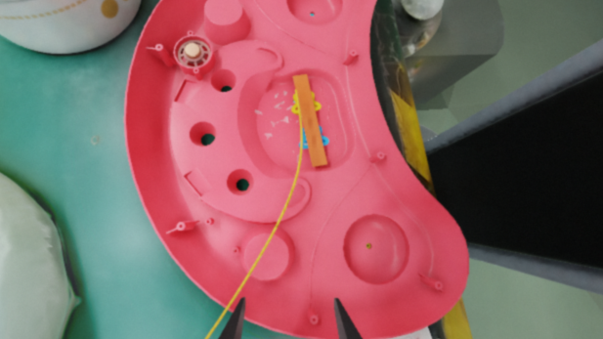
Q: Could you check which is nearer to the camera, the red tray located at 411,257 or pixel 496,161?
A: the red tray located at 411,257
Q: Judging from the image, how far is the red tray located at 411,257 from pixel 496,161?
A: roughly 18.6 centimetres
Q: How far is pixel 122,83 located from pixel 441,266?
A: roughly 30.7 centimetres
Q: For this image, determine the depth of pixel 64,115.
A: roughly 17.0 centimetres
Q: Quick one: depth of pixel 73,106?
A: roughly 17.2 centimetres
